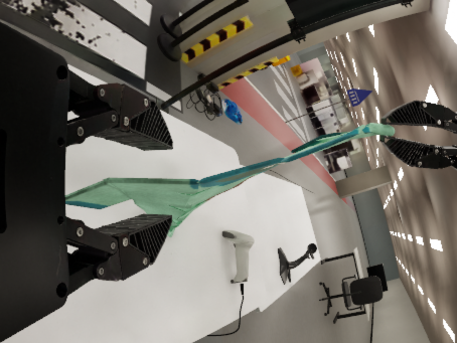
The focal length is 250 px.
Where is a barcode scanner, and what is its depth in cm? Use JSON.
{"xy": [242, 244], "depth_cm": 71.1}
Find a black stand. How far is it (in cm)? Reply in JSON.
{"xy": [283, 260], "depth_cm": 118.4}
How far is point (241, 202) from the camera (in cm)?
91.1
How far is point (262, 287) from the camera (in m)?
0.858
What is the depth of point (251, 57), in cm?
149.5
